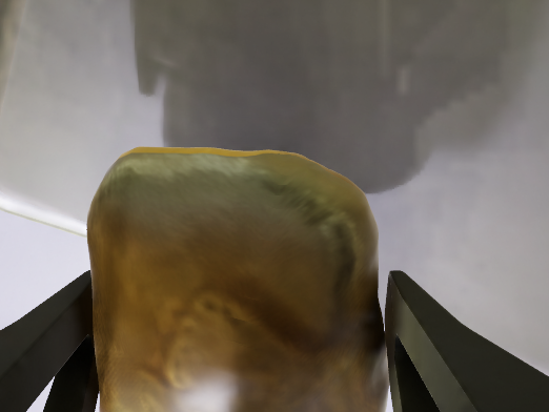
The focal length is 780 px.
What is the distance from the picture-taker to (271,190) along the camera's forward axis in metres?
0.139

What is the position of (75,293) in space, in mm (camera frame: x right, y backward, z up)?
(-38, -148, -17)

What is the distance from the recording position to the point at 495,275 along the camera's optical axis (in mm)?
208

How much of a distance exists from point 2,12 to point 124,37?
27 millimetres

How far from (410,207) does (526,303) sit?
46mm

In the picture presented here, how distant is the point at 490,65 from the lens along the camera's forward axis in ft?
0.580

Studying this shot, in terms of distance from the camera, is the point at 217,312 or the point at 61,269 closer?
the point at 217,312

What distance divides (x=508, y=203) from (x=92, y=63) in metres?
0.107

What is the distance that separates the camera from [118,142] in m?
0.189

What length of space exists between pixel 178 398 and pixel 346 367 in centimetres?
3.3

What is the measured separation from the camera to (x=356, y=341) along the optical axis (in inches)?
5.94

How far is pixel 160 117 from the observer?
0.185 metres

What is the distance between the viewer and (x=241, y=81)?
0.591ft

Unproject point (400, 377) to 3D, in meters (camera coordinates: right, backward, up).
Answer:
(0.025, -0.153, -0.034)

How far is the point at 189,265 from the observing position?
0.139m

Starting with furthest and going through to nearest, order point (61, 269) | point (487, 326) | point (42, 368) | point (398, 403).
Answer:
point (61, 269)
point (487, 326)
point (398, 403)
point (42, 368)

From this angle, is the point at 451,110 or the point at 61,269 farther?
the point at 61,269

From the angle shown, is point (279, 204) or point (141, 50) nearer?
point (279, 204)

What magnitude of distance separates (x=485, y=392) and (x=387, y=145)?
0.300ft

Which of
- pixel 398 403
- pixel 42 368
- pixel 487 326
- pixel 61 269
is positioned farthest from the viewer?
pixel 61 269

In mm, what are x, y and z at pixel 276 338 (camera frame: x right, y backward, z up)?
(0, -139, -24)

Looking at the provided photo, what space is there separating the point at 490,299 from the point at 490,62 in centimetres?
6.9

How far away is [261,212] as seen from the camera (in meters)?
0.139
